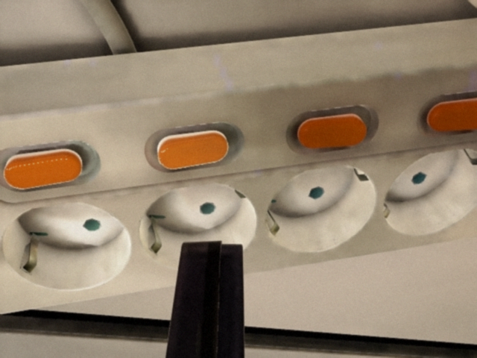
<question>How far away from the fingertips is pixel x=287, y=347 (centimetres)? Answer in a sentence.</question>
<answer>Pixel x=287, y=347 lies roughly 22.6 centimetres from the fingertips.</answer>
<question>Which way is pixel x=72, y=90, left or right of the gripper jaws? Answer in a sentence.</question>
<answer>In the photo, pixel x=72, y=90 is found to the left of the gripper.</answer>
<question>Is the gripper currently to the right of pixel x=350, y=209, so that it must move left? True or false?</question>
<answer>False.</answer>
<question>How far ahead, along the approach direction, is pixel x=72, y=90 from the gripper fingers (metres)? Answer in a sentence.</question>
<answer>Along the tool axis, pixel x=72, y=90 sits beyond the tool tip by 0.061 metres.</answer>
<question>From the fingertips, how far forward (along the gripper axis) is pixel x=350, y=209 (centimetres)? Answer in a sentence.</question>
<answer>Only counting the approach direction, pixel x=350, y=209 is forward of the fingertip plane by 7.2 centimetres.</answer>
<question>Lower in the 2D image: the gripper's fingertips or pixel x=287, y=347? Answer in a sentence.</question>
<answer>Pixel x=287, y=347 is lower in the 2D image.</answer>
